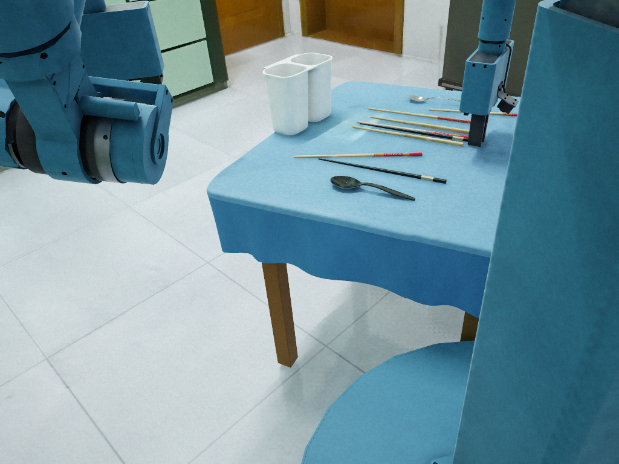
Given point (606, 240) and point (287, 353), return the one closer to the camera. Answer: That would be point (606, 240).
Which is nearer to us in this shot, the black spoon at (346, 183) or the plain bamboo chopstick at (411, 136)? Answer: The black spoon, by the look of it.
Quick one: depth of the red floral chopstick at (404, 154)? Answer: 0.879m or so.
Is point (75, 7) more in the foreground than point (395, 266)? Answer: Yes.
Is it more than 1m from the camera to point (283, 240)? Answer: No.
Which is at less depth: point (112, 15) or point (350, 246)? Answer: It looks like point (112, 15) is nearer.
